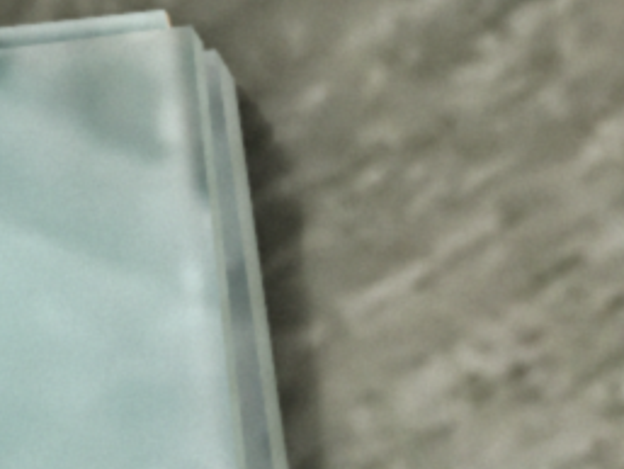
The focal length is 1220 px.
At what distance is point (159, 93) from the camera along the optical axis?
12.9 cm

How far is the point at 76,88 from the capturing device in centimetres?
13.0

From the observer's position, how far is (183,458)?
0.404 feet

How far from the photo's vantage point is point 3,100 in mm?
131

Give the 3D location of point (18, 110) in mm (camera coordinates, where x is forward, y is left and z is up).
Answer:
(130, 30, 13)

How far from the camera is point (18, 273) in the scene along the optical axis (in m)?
0.128

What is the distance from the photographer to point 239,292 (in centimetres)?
13.5

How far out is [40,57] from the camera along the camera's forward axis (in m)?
0.131

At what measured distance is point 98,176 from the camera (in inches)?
5.06

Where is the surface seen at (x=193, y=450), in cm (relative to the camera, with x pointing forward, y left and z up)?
(12.3, 1.2, -2.2)

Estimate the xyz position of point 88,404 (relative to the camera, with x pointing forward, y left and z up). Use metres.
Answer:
(0.125, 0.023, -0.017)

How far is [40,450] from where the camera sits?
125mm
